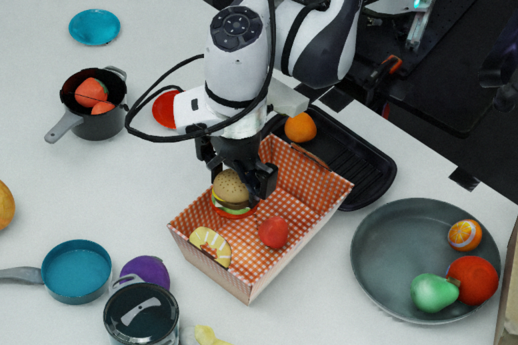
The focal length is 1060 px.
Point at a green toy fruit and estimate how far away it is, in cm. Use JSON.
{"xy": [436, 293], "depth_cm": 165.0}
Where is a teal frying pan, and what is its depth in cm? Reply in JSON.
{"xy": [89, 273], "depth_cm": 172.5}
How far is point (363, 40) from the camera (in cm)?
207.5
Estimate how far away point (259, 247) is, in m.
1.761
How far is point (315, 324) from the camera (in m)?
1.687
